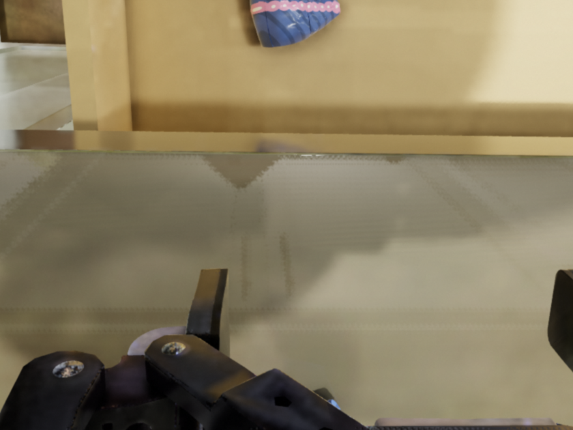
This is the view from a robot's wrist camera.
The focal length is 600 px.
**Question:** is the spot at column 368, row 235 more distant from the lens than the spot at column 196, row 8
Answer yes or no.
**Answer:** No.

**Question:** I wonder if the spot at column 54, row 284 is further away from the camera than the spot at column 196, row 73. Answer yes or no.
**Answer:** No.

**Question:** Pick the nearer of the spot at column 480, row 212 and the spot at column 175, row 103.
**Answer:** spot at column 480, row 212

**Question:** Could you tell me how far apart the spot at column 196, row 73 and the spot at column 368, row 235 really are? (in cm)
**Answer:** 19.5

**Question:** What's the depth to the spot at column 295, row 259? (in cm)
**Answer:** 25.5

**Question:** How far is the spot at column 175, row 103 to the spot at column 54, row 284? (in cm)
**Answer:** 17.9

